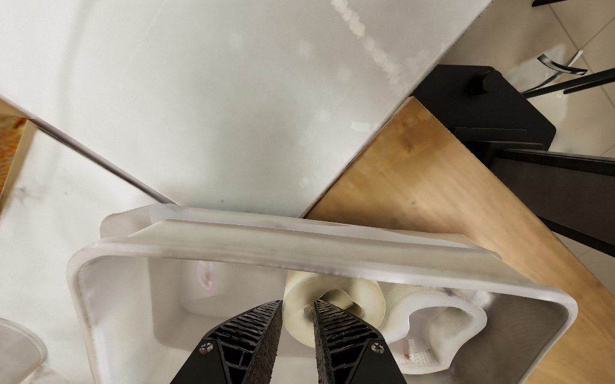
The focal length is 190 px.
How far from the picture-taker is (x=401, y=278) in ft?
0.282

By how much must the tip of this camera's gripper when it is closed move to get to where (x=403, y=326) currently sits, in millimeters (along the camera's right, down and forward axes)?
(72, 16, 3)

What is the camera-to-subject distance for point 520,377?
0.367ft

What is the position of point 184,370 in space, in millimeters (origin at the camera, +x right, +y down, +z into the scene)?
(-42, 61, 63)

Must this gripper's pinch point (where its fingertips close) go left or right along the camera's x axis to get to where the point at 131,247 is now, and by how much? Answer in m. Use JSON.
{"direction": "left", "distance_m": 0.069}

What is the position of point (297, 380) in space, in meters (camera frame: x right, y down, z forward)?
(-0.007, 0.137, 0.135)

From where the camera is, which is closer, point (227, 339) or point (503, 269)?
point (227, 339)

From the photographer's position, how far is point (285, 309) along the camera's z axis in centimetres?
11.3

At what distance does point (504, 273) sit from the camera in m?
0.105

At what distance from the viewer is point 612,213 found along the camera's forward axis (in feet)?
0.984

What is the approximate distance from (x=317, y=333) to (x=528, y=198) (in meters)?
0.586

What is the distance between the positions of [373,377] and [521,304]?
12.4cm

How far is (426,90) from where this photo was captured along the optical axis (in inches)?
21.12

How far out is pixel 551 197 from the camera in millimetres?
374

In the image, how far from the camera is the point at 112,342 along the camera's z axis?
0.107 metres

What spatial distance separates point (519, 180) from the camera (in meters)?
0.431

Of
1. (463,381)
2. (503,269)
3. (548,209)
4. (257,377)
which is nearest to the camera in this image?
(257,377)

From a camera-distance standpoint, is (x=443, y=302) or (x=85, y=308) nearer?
(x=85, y=308)

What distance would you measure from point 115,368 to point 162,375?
0.030m

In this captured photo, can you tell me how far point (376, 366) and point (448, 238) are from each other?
116 mm

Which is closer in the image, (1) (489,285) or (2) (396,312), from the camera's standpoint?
(1) (489,285)

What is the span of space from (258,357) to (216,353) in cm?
1.6

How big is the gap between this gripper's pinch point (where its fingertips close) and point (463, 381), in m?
0.141

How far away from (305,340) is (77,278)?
123mm

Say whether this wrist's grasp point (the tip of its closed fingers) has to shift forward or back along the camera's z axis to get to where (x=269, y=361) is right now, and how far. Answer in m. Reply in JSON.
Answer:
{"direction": "back", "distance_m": 0.040}

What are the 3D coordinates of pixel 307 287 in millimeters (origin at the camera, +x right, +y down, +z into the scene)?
(0, 55, 107)

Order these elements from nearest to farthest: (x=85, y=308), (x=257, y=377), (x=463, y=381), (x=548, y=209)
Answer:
(x=257, y=377) → (x=85, y=308) → (x=463, y=381) → (x=548, y=209)
